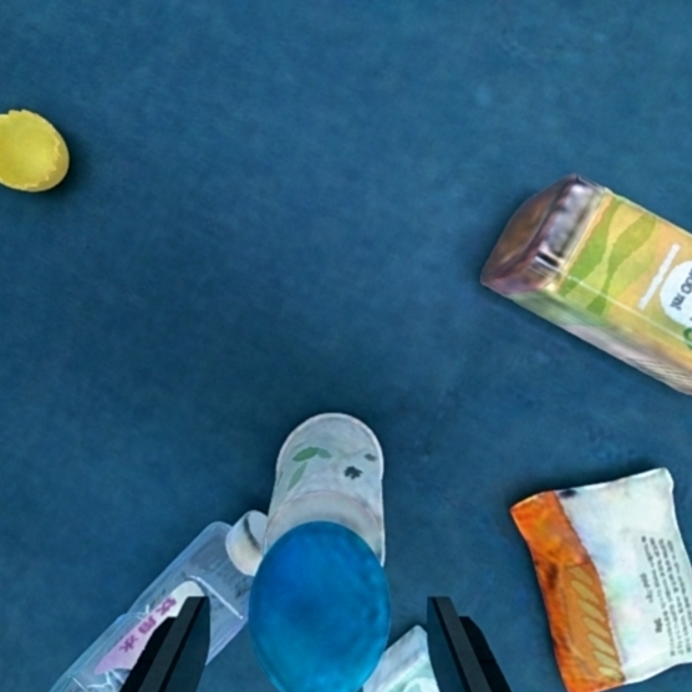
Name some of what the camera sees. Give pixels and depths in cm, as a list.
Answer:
- blue ball (310, 622): 10.9 cm
- yellow tea bottle (651, 261): 16.9 cm
- yellow toy eggshell (28, 146): 20.3 cm

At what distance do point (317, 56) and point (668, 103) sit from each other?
227 millimetres

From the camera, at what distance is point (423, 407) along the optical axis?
0.763 ft

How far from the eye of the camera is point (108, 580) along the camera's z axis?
0.233m

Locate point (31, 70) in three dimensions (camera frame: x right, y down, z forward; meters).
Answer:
(-0.205, -0.180, 0.202)

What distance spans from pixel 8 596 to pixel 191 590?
15.8 cm

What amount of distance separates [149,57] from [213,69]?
42 millimetres

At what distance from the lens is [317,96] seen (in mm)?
212

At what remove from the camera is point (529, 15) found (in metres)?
0.214

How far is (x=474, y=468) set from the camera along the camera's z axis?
238 millimetres

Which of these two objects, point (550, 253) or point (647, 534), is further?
point (647, 534)

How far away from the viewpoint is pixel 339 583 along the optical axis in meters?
0.115

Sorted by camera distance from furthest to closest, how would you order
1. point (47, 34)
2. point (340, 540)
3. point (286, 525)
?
point (47, 34) > point (286, 525) > point (340, 540)

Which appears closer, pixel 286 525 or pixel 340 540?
pixel 340 540

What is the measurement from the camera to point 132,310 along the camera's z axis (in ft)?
0.717

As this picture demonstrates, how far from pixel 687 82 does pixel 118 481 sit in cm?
45.2

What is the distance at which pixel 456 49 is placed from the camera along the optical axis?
21.4 centimetres

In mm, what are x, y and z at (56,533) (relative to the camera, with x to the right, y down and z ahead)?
(-195, 125, 229)
